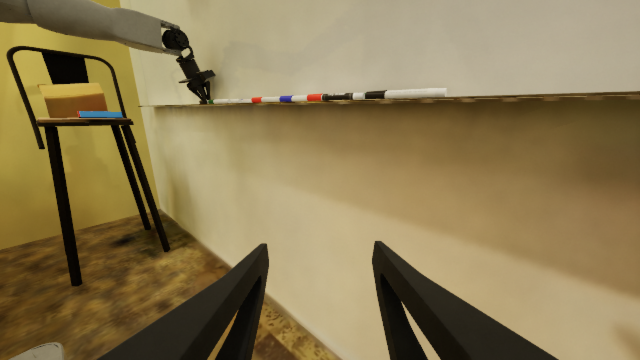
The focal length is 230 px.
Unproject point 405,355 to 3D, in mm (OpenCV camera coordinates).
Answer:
(31, 63, 81)

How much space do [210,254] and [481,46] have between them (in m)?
1.447

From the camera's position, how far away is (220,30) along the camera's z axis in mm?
784

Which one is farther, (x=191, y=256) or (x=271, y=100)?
(x=191, y=256)

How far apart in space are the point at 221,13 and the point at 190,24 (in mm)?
249

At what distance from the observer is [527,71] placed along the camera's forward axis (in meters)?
0.323

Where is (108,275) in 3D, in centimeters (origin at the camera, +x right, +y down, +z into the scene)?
(-105.3, 47.6, 112.1)

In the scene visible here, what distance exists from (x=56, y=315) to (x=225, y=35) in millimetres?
1272

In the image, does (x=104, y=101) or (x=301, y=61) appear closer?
(x=301, y=61)

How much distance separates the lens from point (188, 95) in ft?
3.453

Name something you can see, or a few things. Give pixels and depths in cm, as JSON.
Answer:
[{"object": "blue block", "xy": [99, 114], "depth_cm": 104.5}, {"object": "marker", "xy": [337, 96], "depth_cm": 46.9}, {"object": "furniture", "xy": [76, 65], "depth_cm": 118.2}]

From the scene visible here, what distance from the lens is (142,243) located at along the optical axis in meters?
1.396

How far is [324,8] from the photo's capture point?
509 millimetres

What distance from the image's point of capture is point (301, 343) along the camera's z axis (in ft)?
2.647

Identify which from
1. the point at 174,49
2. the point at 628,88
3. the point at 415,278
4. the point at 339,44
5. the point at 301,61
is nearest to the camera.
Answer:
the point at 415,278

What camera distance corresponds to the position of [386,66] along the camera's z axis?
1.469ft

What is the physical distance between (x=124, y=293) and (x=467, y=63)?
1.470 m

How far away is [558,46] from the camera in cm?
30.0
